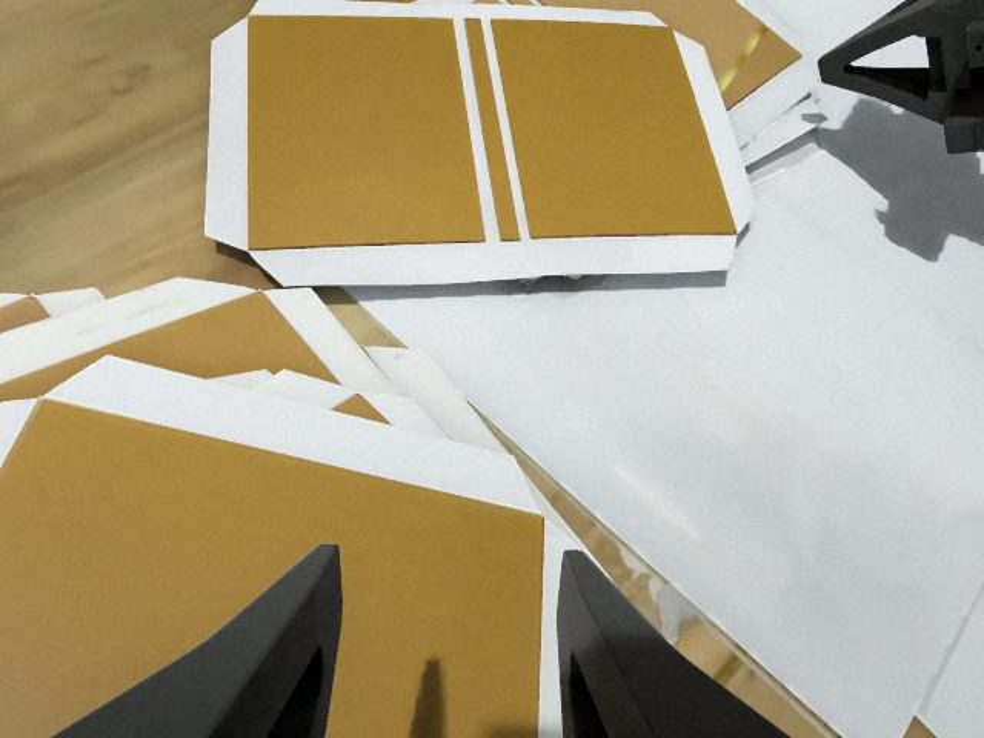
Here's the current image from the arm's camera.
Q1. Q: in the gripper's own frame, how should the end effector translate to align with the translucent whitish scrap at pixel (678, 612) in m?
A1. right: 0.092 m and down: 0.166 m

Q2. Straight-line distance, gripper fingertips to point (958, 286) in m?
A2. 0.439 m

Q3. find the forward offset of the translucent whitish scrap at pixel (678, 612) from the fingertips along the gripper's pointing direction
Give it in m.
A3. 0.161 m

Q4. Tell me how to nudge the arm so it's aiming right at point (692, 638). Give it in m.
A4. right: 0.098 m and down: 0.175 m

Q5. After going 0.1 m forward, am I still short of point (629, 426)? Return a boolean.
A5. true

Q6. distance left right from fingers to point (629, 426) in m?
A6. right: 0.077 m

